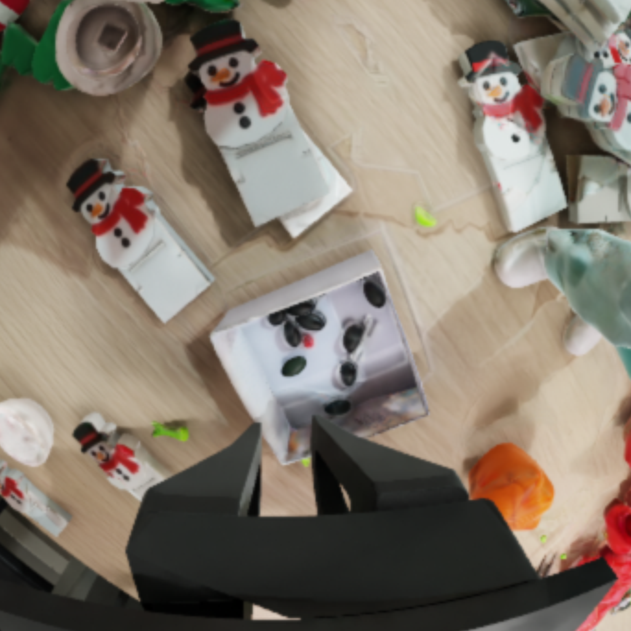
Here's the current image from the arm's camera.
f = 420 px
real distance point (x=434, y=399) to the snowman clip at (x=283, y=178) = 130 mm
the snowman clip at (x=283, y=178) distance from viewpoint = 147 mm
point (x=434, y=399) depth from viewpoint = 203 mm
